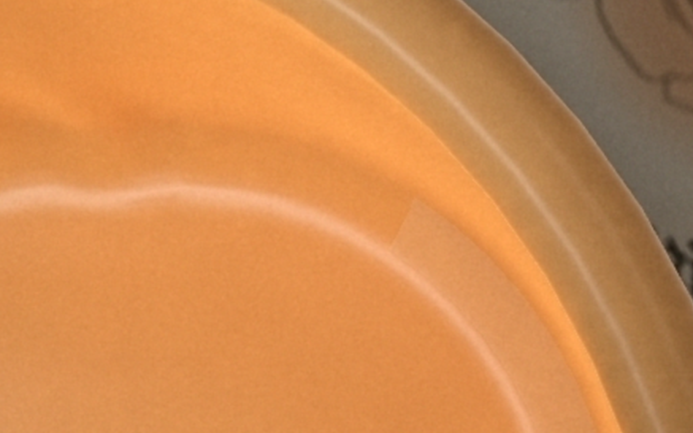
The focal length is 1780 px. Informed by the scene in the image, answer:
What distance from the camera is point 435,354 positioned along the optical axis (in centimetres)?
16.1

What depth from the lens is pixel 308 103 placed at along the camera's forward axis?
14.4 centimetres

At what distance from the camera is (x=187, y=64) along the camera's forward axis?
0.142 meters

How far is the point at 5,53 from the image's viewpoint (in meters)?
0.143

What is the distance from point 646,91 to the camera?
162 mm

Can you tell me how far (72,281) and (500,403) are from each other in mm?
42

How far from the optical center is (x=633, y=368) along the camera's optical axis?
92 mm

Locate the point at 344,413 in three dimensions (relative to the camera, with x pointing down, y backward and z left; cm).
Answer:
(1.8, -16.3, 0.0)

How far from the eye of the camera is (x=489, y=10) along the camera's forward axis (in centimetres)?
16.6

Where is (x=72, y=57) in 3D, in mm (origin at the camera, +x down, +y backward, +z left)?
(-13, -144, 22)

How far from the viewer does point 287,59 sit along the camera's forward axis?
129 mm

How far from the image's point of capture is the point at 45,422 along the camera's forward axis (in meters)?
0.170

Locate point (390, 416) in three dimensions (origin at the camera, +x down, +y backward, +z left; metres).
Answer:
(0.018, -0.162, -0.004)
